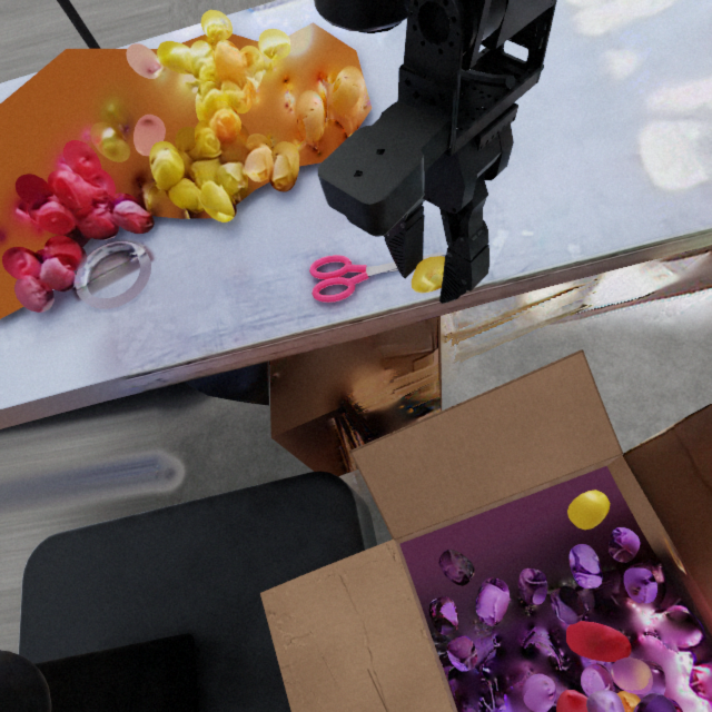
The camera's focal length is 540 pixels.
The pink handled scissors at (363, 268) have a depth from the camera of 23.7 in.
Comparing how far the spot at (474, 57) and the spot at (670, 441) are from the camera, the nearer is the spot at (474, 57).
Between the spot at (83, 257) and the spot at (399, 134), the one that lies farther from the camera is the spot at (83, 257).
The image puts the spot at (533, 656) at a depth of 25.0 in.
